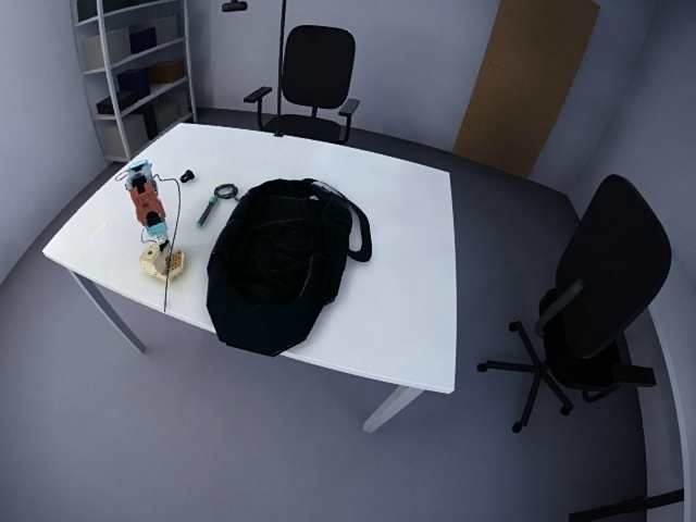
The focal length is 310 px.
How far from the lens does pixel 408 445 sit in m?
1.122

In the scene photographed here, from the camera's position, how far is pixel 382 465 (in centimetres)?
105.4

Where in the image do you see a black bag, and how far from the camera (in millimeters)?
(264,282), 675 millimeters

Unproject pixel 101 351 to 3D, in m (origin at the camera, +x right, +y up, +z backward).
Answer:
(-1.244, -0.459, -1.147)

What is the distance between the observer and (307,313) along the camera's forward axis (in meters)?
0.605

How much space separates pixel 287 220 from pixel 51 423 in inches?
61.50

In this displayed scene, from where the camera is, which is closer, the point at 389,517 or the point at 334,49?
the point at 389,517

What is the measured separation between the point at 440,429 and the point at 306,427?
23.32 inches

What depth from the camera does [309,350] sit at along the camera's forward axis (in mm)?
589

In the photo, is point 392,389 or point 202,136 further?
point 392,389

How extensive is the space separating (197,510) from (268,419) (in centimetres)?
51.7

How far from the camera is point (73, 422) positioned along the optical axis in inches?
34.59

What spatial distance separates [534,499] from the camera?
935mm

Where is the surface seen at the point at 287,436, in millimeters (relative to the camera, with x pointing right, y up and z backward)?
(-247, -718, -1094)

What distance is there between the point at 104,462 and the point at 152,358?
575 mm

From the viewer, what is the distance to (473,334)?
1529mm

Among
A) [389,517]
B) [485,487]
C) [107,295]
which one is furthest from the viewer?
[107,295]

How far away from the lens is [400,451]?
1101mm
